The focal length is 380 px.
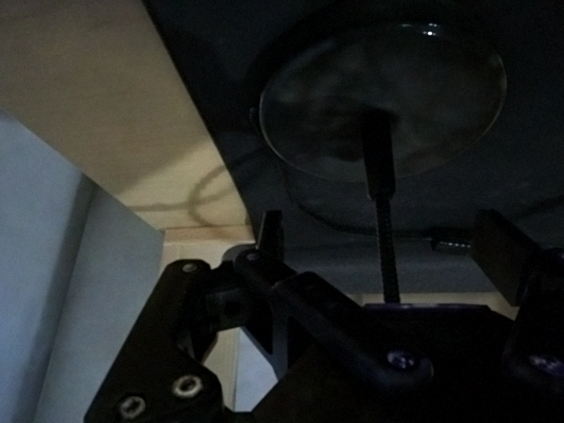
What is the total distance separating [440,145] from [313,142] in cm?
7.1

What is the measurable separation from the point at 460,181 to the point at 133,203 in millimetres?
281

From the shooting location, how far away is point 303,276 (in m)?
0.097

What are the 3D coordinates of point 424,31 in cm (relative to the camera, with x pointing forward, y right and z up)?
(14.7, 5.5, 6.9)

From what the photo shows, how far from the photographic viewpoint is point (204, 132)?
25.1 centimetres

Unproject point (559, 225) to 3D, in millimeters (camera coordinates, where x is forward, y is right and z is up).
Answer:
(327, 238, -12)

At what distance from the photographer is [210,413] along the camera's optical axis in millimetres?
70

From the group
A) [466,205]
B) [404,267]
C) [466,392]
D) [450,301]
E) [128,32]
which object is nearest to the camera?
[466,392]

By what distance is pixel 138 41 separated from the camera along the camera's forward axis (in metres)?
0.186

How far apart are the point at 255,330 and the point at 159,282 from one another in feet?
0.111

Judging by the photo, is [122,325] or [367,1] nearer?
[367,1]

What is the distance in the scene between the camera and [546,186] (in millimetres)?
294

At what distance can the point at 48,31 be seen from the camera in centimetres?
18.2

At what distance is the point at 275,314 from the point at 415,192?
24.0cm

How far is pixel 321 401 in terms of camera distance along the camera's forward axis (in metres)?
0.071

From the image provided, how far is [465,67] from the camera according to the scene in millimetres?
162
